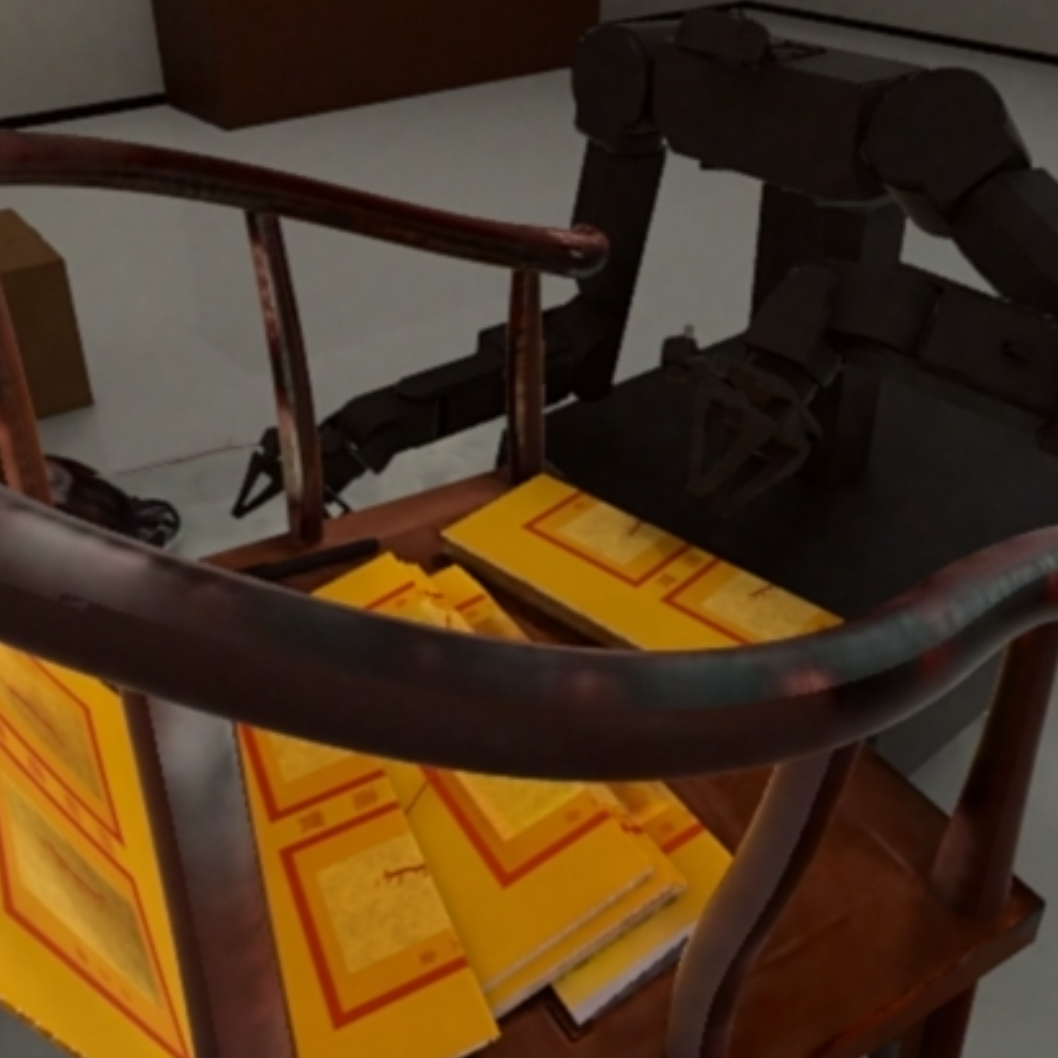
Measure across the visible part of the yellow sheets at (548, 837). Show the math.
Real span: about 11.2 cm
Opposite edges: (446, 908), (611, 794)
Span in pixels = sqrt((611 - 446)^2 + (908 - 794)^2) = 201 px
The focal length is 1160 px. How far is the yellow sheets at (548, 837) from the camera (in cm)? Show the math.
Depth = focal length * real span / span in pixels = 1160 * 11.2 / 201 = 64.6 cm
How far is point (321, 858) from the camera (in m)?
0.650
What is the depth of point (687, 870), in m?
0.635
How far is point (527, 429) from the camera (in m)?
0.989
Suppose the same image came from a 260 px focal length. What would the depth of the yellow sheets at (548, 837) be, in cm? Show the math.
Depth = focal length * real span / span in pixels = 260 * 11.2 / 201 = 14.5 cm
